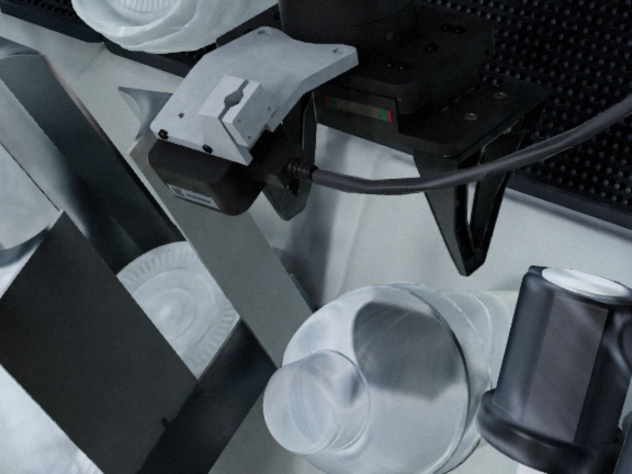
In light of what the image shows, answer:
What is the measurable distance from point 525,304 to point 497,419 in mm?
37

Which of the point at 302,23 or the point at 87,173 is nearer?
the point at 302,23

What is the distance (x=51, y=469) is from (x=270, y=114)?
287 millimetres

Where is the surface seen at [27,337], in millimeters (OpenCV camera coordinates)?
(-131, 46, 770)

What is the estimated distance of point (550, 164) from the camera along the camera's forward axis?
84.9 cm

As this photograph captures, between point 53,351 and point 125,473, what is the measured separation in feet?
0.33

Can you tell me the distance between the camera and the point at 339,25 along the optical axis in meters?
0.67

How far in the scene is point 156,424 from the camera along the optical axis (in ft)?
2.84

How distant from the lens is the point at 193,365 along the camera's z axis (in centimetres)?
90.1

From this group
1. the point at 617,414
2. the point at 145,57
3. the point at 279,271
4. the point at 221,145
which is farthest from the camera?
the point at 145,57

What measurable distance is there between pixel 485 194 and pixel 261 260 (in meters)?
0.20

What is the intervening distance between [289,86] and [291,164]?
0.03 meters

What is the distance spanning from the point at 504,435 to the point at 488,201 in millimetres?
205

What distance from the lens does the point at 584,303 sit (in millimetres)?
505

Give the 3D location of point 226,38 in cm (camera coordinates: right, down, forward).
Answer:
(-3.8, -8.3, 70.8)

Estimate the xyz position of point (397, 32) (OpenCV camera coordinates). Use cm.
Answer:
(3.3, -8.2, 67.4)

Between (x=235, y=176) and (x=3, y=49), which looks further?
(x=3, y=49)

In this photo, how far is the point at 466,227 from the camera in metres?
0.70

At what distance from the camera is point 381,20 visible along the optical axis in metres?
0.67

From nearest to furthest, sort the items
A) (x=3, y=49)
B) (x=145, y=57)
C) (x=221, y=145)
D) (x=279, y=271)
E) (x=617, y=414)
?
(x=617, y=414) < (x=221, y=145) < (x=3, y=49) < (x=279, y=271) < (x=145, y=57)

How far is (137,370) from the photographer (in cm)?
84.0

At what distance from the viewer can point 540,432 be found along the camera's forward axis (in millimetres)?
514

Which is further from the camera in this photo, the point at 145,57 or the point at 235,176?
the point at 145,57
